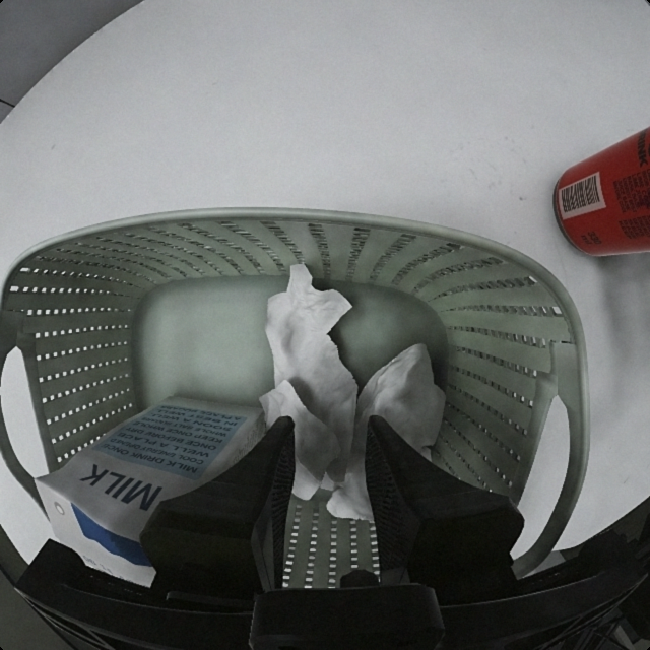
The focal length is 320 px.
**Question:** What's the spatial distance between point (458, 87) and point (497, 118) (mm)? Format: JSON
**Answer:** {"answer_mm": 30}

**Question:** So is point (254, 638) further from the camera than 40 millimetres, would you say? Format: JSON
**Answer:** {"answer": false}

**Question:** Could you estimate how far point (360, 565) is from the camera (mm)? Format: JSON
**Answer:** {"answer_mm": 124}

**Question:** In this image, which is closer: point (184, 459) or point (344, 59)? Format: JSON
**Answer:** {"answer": "point (184, 459)"}

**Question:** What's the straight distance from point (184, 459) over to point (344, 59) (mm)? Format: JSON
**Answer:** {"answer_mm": 226}

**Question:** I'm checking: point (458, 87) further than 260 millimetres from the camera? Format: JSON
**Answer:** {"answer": false}

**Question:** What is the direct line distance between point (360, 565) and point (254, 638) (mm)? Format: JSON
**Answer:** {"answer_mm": 139}

